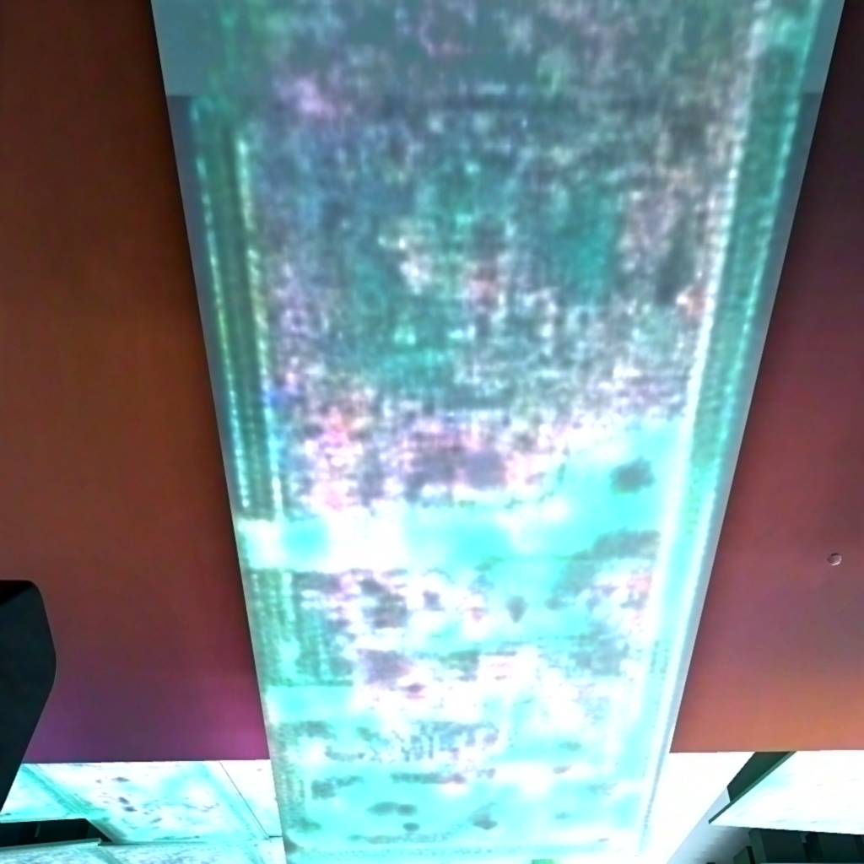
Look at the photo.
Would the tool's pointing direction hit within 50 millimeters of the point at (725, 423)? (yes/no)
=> yes
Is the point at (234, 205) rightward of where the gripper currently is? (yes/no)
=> no
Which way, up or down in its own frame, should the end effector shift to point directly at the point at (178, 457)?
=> down
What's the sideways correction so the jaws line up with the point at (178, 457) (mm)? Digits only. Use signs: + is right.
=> -44
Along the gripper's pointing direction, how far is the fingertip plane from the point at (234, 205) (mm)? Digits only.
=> 26
